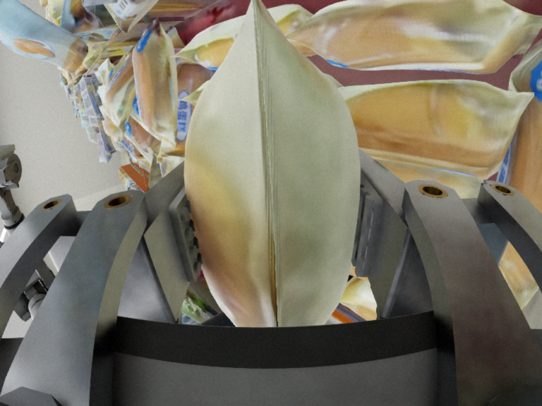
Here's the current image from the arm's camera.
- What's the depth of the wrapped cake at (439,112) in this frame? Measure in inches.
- about 4.4 in
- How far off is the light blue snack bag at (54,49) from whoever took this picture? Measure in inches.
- about 8.0 in
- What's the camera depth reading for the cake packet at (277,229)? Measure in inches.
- about 1.5 in
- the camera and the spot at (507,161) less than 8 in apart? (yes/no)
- yes
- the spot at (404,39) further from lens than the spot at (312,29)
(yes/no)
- no
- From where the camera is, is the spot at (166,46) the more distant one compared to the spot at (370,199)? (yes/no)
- yes
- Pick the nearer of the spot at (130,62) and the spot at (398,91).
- the spot at (398,91)
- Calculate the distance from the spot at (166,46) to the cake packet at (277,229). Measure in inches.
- about 11.3 in
